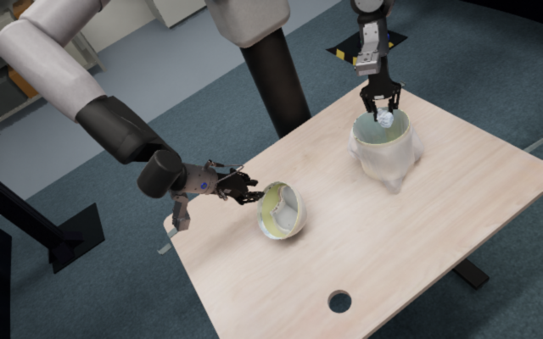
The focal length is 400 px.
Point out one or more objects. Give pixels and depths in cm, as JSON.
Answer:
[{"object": "white crumpled paper ball", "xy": [383, 116], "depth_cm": 91.8}, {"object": "tabletop bin", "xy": [402, 147], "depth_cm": 90.5}]

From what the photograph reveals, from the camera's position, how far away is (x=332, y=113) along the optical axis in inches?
47.90

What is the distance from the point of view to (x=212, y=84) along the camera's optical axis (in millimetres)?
2711

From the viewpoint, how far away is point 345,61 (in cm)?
239.0

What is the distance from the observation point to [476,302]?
4.228ft

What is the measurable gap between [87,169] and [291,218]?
6.385ft

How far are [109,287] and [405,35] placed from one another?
6.905ft

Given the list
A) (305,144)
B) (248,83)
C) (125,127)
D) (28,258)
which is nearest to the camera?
(125,127)

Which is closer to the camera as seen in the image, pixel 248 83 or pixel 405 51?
pixel 405 51

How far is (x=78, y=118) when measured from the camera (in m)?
0.701

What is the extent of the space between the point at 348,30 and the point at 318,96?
655 mm

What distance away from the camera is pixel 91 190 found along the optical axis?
2.362m

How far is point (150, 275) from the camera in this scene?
1.797 m

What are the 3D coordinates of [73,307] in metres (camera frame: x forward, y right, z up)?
(1.818, -0.901, -0.627)

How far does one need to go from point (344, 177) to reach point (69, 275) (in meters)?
1.580

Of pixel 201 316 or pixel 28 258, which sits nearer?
pixel 201 316

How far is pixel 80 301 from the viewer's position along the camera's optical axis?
1.828m

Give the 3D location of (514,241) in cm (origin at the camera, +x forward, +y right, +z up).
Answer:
(137.7, 83.7, -25.0)
